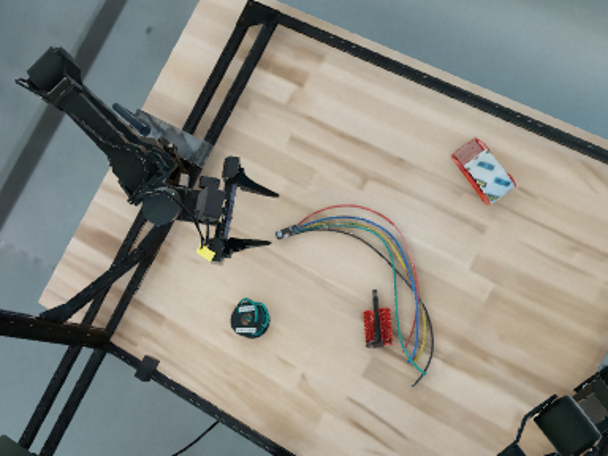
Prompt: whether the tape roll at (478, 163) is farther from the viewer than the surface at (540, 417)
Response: Yes

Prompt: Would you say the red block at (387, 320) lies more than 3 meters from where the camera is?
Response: No

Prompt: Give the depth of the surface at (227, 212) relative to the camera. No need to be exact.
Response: 1.7 meters

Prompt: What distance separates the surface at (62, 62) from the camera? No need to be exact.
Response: 1.7 meters

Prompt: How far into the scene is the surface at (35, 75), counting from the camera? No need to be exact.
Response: 1.7 meters

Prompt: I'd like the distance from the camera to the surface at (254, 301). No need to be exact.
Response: 1.8 meters

